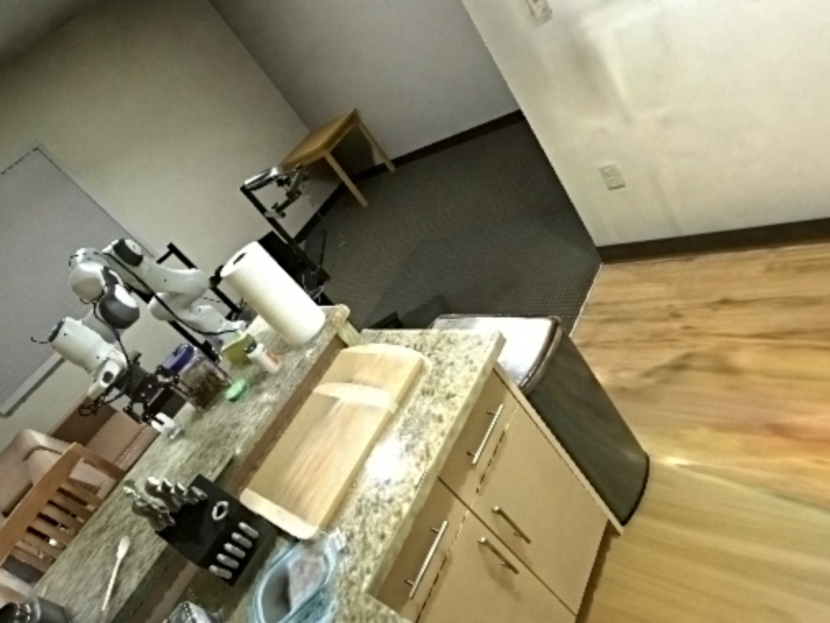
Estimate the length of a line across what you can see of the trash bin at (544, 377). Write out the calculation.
Real span: about 71.3 cm
Opposite edges: (484, 314), (647, 479)
Span in pixels = sqrt((647 - 484)^2 + (479 - 314)^2) = 232 px
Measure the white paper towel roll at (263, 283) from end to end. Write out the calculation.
Real span: about 30.2 cm
Opposite edges: (235, 255), (315, 335)
Span in pixels = sqrt((315 - 235)^2 + (335 - 255)^2) = 113 px
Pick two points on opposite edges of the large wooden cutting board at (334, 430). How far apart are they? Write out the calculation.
Real span: about 48.9 cm
Opposite edges: (274, 525), (389, 345)
Span in pixels = sqrt((389 - 274)^2 + (525 - 345)^2) = 214 px
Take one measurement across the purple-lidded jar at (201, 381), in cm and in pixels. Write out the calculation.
Real span: about 14.4 cm
Opposite edges: (183, 366), (221, 398)
Span in pixels = sqrt((221 - 183)^2 + (398 - 366)^2) = 50 px
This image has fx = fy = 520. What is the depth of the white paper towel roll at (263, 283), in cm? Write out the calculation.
Distance = focal length * real span / span in pixels = 520 * 30.2 / 113 = 139.0 cm
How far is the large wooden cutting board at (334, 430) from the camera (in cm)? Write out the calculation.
Distance = focal length * real span / span in pixels = 520 * 48.9 / 214 = 118.8 cm
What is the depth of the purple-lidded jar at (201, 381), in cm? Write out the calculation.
Distance = focal length * real span / span in pixels = 520 * 14.4 / 50 = 149.8 cm
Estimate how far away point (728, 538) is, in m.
1.345
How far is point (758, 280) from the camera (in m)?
1.837
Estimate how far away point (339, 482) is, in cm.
105.6
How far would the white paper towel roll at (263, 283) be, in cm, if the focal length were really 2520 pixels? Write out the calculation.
Distance = focal length * real span / span in pixels = 2520 * 30.2 / 113 = 673.5 cm
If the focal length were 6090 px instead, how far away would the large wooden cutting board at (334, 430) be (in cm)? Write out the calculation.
Distance = focal length * real span / span in pixels = 6090 * 48.9 / 214 = 1391.6 cm
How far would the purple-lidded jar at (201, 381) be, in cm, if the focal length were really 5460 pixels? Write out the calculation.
Distance = focal length * real span / span in pixels = 5460 * 14.4 / 50 = 1572.5 cm
